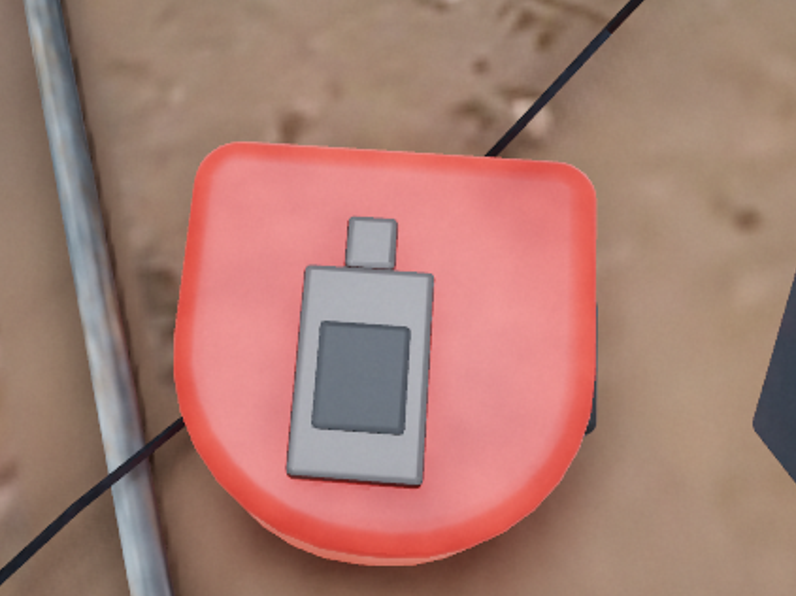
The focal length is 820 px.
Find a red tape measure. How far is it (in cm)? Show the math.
Position in the image: (385, 376)
Edge pixels: (173, 344), (597, 372)
Apparent size = √((597 − 173)² + (372 − 344)²) = 425 px
True size ≈ 6.4 cm
Depth = focal length × true size ÷ apparent size = 820 × 6.4 ÷ 425 = 12.3 cm
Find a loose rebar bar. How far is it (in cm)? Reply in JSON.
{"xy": [63, 123], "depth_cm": 17.0}
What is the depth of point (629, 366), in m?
0.160
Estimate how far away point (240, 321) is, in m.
0.126
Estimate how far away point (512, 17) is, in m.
0.175
